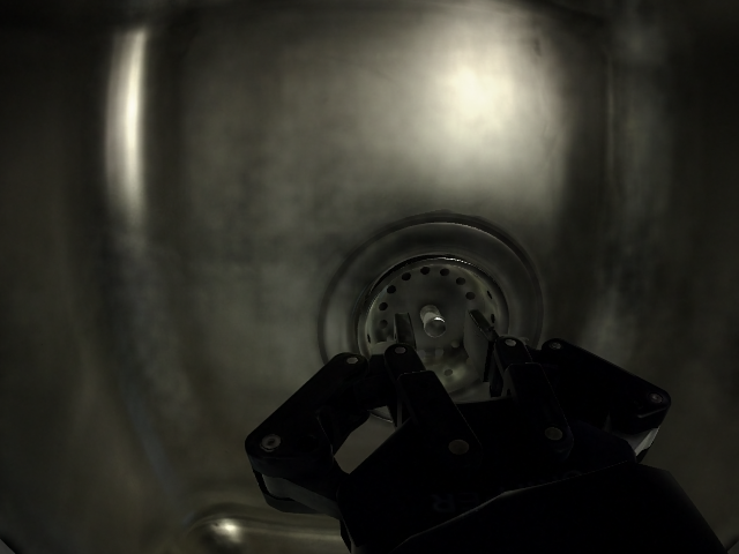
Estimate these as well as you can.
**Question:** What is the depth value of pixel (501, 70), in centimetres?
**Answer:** 12.4cm

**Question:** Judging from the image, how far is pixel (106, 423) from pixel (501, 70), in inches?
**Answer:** 10.3in

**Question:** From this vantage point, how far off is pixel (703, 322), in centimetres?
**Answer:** 9.7cm

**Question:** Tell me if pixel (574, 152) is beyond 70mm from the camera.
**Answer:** yep

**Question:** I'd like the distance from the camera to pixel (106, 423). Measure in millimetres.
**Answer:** 128mm

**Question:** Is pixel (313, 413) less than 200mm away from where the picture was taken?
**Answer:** yep

